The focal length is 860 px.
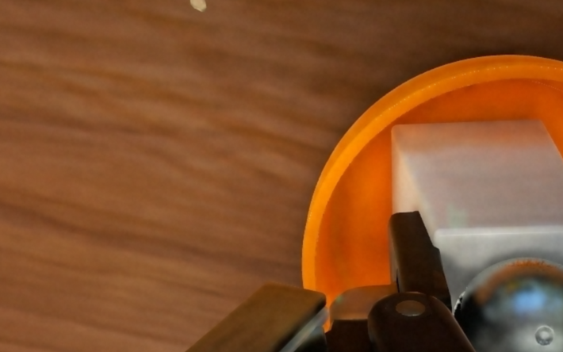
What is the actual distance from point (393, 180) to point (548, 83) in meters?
0.042

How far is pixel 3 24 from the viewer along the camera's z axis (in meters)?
0.211

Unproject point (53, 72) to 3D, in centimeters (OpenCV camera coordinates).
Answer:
(-5.7, -2.6, 21.5)

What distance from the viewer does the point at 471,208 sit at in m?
0.154

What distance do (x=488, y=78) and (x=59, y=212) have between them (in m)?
0.122

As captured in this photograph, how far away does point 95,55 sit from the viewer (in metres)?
0.211

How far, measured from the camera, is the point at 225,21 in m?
0.203

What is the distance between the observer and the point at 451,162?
0.573 feet

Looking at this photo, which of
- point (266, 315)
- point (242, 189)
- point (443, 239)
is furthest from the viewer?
point (242, 189)

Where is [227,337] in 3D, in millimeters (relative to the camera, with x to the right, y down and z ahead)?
(-7, 21, 111)

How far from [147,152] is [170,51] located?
28 mm

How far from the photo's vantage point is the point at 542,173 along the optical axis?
0.549ft

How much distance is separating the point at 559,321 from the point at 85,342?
15.8cm

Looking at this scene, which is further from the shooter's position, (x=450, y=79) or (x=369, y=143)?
(x=369, y=143)

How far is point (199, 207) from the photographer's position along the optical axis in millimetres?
226

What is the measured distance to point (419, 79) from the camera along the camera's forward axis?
0.594 feet

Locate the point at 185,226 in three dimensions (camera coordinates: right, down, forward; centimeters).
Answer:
(-2.6, 1.3, 22.9)

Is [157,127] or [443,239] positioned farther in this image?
[157,127]

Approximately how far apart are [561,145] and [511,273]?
0.077 m

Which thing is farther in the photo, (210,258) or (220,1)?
(210,258)

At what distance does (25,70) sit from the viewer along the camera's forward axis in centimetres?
21.6

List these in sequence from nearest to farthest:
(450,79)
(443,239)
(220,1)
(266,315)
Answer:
(266,315) < (443,239) < (450,79) < (220,1)

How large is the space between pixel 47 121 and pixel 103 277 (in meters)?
0.047
